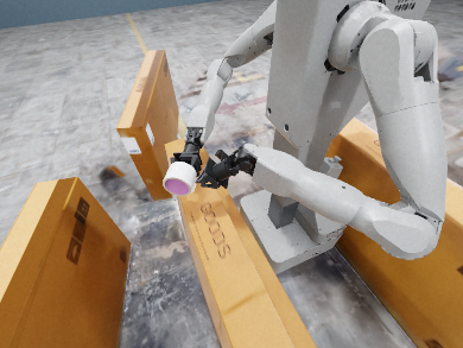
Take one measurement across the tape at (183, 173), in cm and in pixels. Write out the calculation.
Physical size: about 9.2 cm
Endpoints: (168, 169), (194, 176)
Apparent size = sqrt((194 - 168)^2 + (176 - 169)^2) = 27 px
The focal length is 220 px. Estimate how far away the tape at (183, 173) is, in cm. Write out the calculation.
Distance from the camera = focal length * physical size / apparent size = 220 * 9.2 / 27 = 75.0 cm
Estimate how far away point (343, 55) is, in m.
0.550
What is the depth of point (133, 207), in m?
1.795
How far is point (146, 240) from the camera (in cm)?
158.8
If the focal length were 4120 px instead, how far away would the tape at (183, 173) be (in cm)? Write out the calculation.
Distance from the camera = focal length * physical size / apparent size = 4120 * 9.2 / 27 = 1403.9 cm
